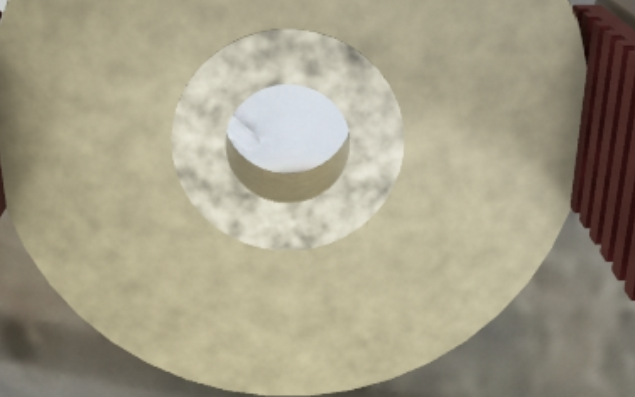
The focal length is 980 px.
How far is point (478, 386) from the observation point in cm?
27.1

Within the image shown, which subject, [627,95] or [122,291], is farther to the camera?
[122,291]

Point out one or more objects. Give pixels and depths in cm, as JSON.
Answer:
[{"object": "pale yellow disc", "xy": [473, 48], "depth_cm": 10.7}]

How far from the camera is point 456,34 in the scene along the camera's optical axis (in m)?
0.106

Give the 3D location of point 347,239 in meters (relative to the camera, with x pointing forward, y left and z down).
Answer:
(0.115, -0.003, 0.005)

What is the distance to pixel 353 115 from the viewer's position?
0.109 metres

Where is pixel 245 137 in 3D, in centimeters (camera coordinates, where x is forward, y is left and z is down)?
(23.1, 1.7, -1.4)

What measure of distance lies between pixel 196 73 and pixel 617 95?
43mm

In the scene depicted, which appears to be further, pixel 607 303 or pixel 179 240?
pixel 607 303

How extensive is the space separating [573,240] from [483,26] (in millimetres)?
158

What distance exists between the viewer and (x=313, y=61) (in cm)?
10.7

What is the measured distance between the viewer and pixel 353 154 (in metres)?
0.111

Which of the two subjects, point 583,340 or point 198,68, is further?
point 583,340

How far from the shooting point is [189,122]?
0.109 m

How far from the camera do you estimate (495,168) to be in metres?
0.112

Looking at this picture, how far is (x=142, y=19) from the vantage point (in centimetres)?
10.5

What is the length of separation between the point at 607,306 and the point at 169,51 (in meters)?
0.186
